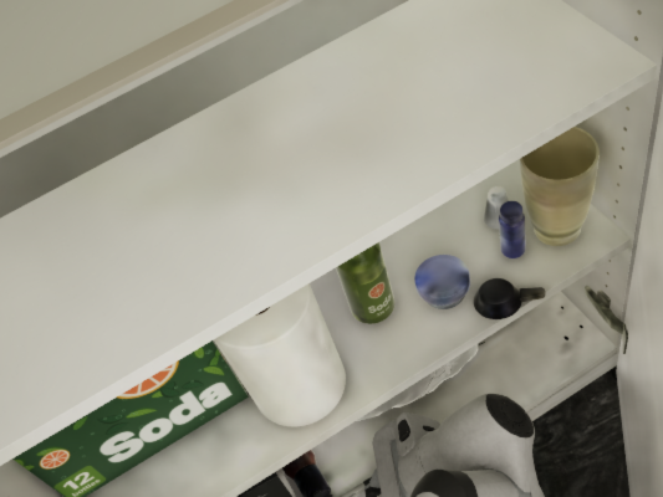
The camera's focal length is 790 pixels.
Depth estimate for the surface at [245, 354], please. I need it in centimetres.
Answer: 80.3
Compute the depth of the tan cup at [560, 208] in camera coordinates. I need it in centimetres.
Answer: 93.7
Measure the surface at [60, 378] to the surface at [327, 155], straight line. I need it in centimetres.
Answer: 33.0
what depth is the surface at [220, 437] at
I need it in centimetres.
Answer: 95.5
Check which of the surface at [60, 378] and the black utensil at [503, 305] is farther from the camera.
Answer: black utensil at [503, 305]
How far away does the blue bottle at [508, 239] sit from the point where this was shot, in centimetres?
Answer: 98.9
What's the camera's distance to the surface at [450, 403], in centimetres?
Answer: 122.0
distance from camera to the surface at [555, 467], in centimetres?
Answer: 164.7
